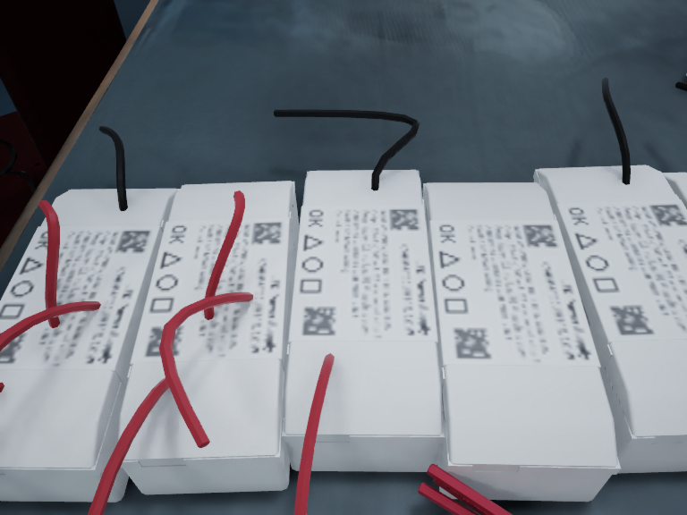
Input: Looking at this photo, is the surface at x=323, y=238 farther from the camera than the surface at x=240, y=376?
Output: Yes.
Input: What is the depth value of the surface at x=350, y=330 in millimeters? Leave out the unit.
Output: 141
Input: What distance separates the wired component at x=231, y=264 from the camera in millimeters? Leave out the unit.
Output: 157
Input: what is distance of the surface at x=640, y=288 to the camera
[millimeters] Leave out the unit.
Output: 147
Input: how far is the wired component at x=231, y=264 from the surface at x=479, y=304 in real life
[millimeters] Leave out the unit.
Output: 64
